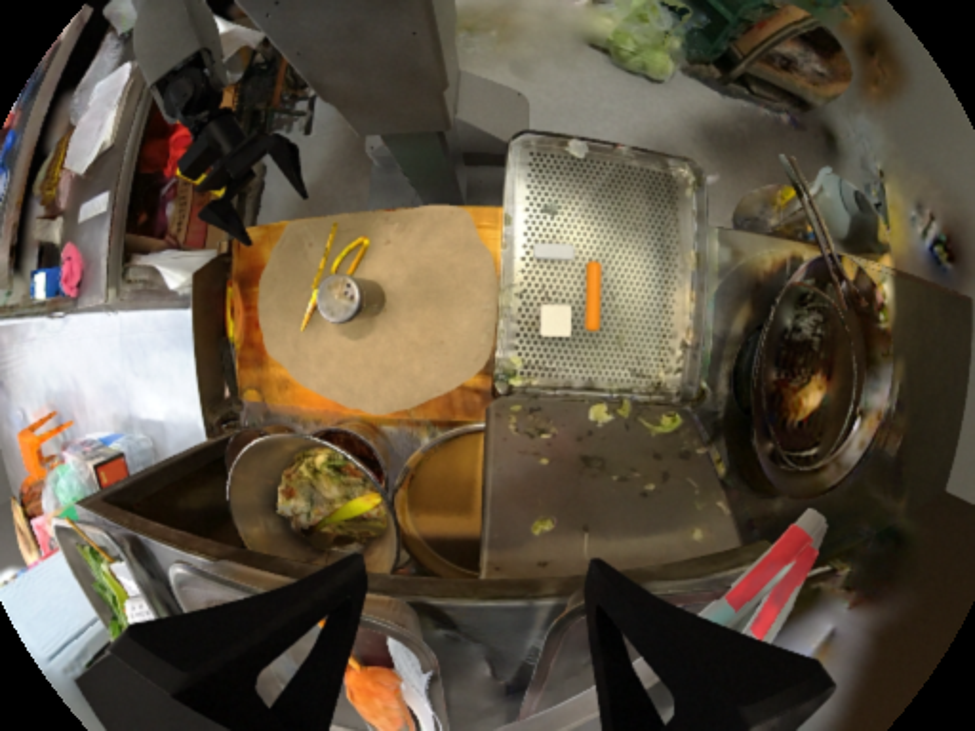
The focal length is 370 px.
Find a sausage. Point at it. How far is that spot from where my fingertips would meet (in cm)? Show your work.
Where the fingertips would meet: pixel (474, 576), depth ≈ 10.0 cm
Sausage: pixel (596, 284), depth ≈ 48.9 cm
Ahead = object depth − fingertip depth = 48.9 − 10.0 = 38.9 cm
Right of the fingertips ≈ 15.4 cm
Down from the fingertips ≈ -17.5 cm
Straight-line distance = √(ahead² + right² + down²) = √(38.9² + 15.4² + (-17.5)²) = 45.3 cm
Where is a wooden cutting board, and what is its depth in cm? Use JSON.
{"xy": [246, 271], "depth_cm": 55.5}
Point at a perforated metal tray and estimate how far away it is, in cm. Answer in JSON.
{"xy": [612, 195], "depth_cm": 48.7}
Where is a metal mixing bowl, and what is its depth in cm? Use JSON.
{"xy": [261, 454], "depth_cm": 47.4}
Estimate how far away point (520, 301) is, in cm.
51.3
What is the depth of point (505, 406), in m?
0.484
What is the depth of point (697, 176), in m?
0.463
